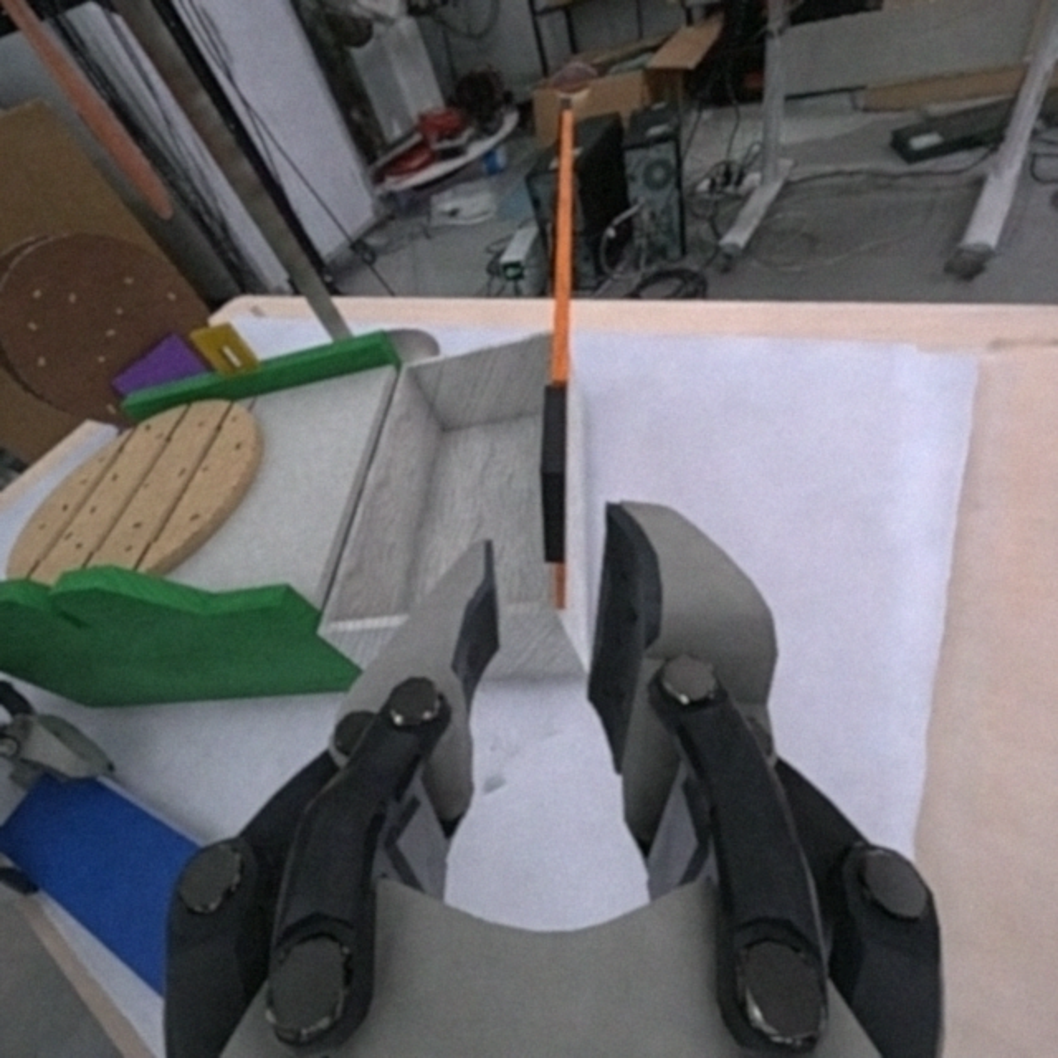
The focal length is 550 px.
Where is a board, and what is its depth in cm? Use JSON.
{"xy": [124, 619], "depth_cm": 25.5}
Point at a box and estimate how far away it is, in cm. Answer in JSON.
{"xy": [453, 458], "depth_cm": 40.7}
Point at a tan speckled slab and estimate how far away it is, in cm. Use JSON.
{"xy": [144, 453], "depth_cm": 37.3}
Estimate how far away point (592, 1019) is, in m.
0.053
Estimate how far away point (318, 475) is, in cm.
31.8
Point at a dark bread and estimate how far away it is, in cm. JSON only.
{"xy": [136, 303], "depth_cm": 51.9}
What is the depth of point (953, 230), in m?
1.415
